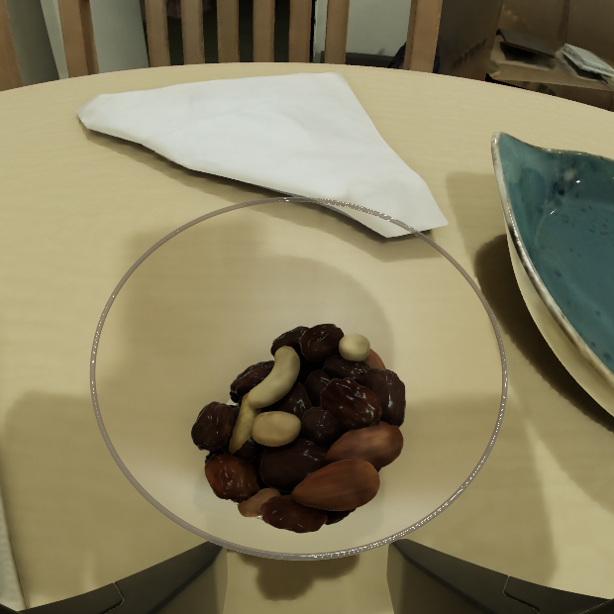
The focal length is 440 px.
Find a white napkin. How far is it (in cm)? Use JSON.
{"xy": [262, 115], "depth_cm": 26.1}
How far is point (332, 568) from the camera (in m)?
0.121
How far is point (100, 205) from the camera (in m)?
0.220
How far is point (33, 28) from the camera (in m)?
1.177
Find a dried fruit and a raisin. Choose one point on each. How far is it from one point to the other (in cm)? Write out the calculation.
Dried fruit: at (349, 403), depth ≈ 11.9 cm
Raisin: at (390, 403), depth ≈ 11.9 cm
Difference across the image ≈ 1.2 cm
Depth difference = 11.9 - 11.9 = 0.0 cm
Straight-line distance = √(difference across the image² + depth difference²) = √(1.2² + 0.0²) = 1.2 cm
